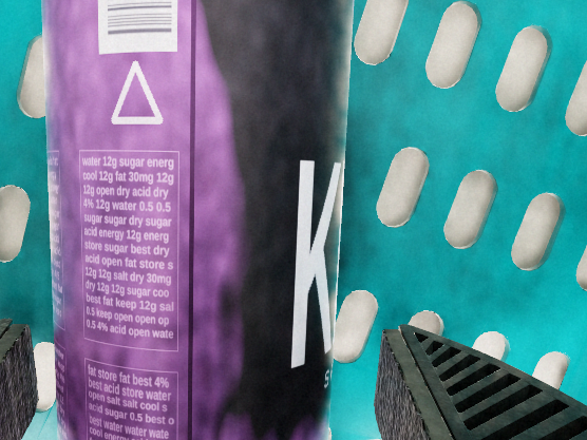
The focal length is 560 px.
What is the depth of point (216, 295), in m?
0.086
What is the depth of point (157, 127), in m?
0.081
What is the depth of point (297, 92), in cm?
8.5
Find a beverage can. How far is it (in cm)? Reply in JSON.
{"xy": [162, 395], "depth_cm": 8.9}
